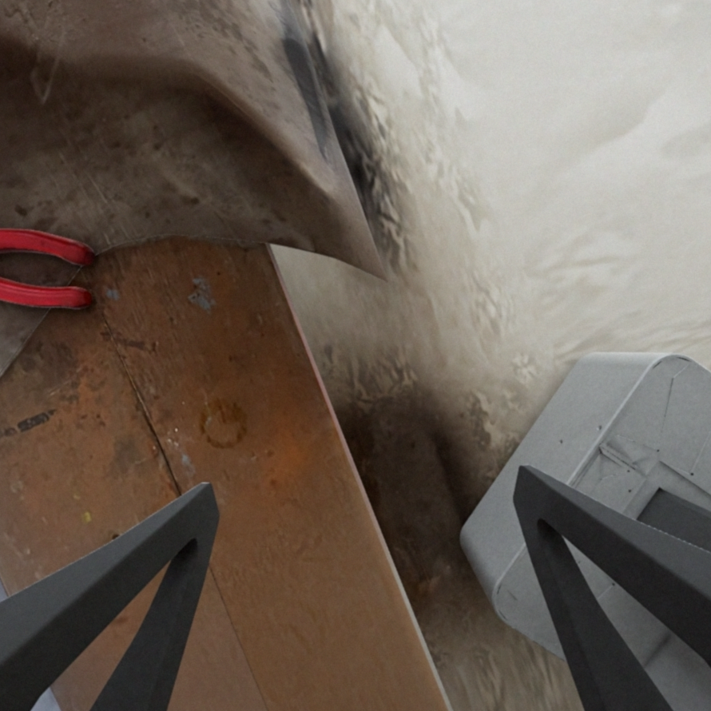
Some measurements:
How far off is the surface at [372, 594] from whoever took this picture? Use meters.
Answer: I'd say 0.331m.
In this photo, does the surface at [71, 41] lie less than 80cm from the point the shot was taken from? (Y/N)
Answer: Y
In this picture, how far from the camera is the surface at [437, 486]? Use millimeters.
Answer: 800mm.
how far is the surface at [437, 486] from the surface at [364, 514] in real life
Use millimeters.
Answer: I'd say 519mm.
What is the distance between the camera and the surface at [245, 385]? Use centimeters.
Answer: The camera is 33.0cm from the surface at [245, 385].
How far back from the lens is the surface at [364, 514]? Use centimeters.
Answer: I'd say 33.2cm.
